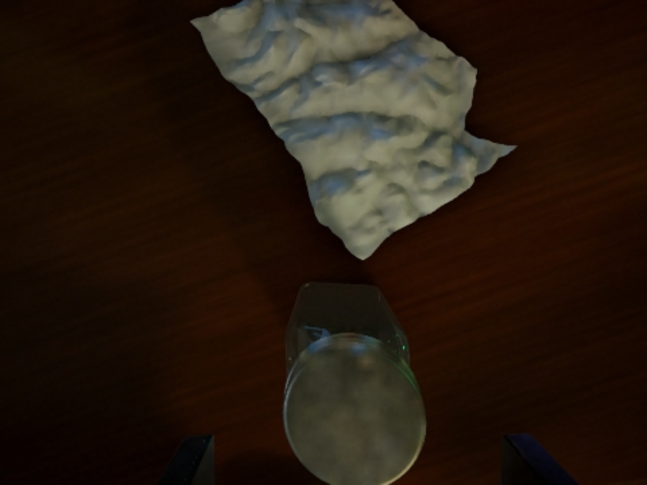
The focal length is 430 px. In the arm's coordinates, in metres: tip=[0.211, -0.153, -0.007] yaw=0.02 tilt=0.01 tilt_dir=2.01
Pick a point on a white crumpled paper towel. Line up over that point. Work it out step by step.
White crumpled paper towel: pixel (384, 134)
Spot straight below the gripper: (351, 430)
Offset right in the image ≈ 0.023 m
Offset up in the image ≈ 0.107 m
Image right, in the arm's axes = (cos(yaw), sin(yaw)) = (cos(0.02), sin(0.02)) = (1.000, 0.020)
Image up, in the arm's axes = (-sin(yaw), cos(yaw)) = (-0.020, 1.000)
Move = offset right × image right + offset up × image up = 0.023 × (1.000, 0.020) + 0.107 × (-0.020, 1.000) = (0.021, 0.107) m
Goal = tip + move = (0.211, -0.153) + (0.021, 0.107) = (0.232, -0.046) m
Length of the move = √(0.021² + 0.107²) = 0.109 m
Lined up before moving (within 0.02 m)? 0.109 ≥ 0.02, so no
